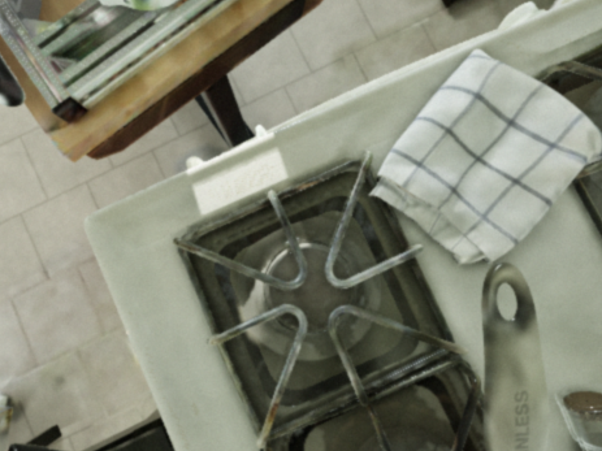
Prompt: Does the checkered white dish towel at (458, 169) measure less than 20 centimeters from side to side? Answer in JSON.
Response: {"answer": true}

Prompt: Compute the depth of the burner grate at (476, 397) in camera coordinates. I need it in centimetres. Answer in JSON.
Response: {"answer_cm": 25.3}

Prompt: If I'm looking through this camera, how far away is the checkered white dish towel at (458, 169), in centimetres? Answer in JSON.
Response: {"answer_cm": 27.8}

